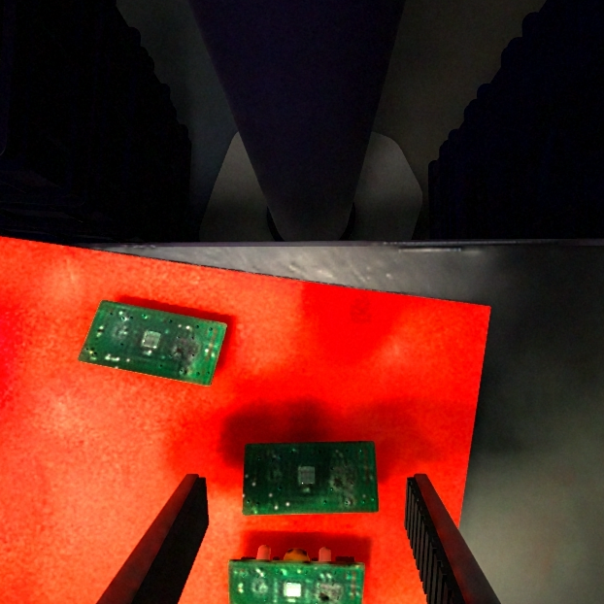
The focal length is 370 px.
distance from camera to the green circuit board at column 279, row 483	155 mm
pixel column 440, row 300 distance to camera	174 mm
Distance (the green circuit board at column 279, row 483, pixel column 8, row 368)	137 mm
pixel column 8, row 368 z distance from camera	180 mm
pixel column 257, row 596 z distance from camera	154 mm
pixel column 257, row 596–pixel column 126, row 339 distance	123 mm
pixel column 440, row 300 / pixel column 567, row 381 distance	73 mm
